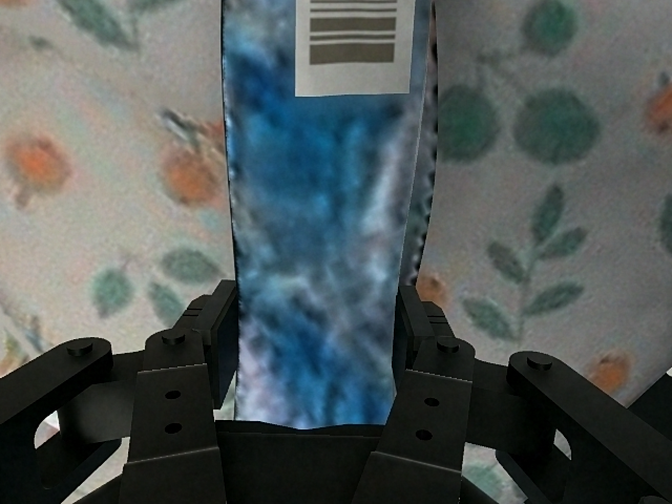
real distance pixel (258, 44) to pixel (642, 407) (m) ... 0.36
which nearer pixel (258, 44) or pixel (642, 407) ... pixel (258, 44)
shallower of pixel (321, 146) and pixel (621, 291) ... pixel (321, 146)
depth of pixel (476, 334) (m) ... 0.23
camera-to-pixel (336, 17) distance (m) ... 0.12
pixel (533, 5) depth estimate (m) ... 0.19
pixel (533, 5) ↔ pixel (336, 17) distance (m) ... 0.11
